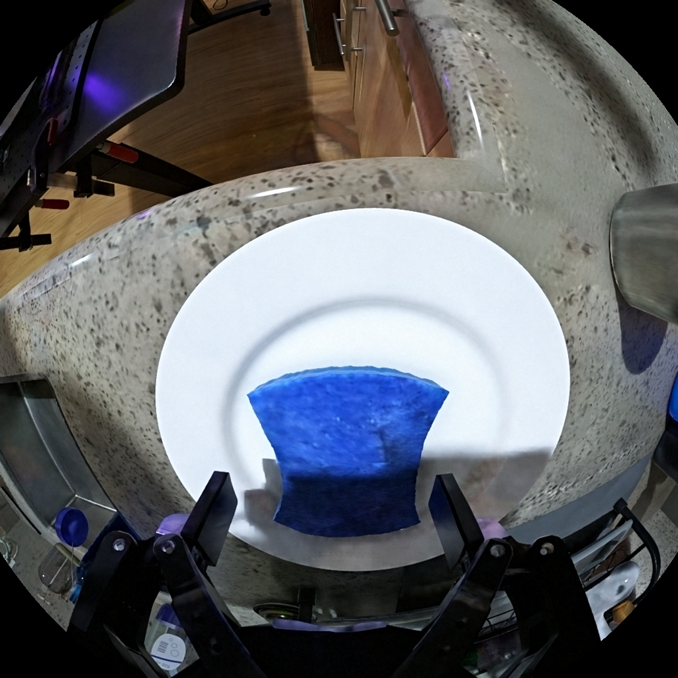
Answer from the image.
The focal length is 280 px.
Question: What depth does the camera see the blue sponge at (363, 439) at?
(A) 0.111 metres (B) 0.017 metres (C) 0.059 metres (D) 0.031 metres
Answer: A

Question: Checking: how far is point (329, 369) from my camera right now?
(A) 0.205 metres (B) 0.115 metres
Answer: B

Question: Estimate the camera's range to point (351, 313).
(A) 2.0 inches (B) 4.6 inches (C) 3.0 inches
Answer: B

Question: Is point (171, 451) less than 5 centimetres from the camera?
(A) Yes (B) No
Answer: B

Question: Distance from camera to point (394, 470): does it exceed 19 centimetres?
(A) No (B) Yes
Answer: A

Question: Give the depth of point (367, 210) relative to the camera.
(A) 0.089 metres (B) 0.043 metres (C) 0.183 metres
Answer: A

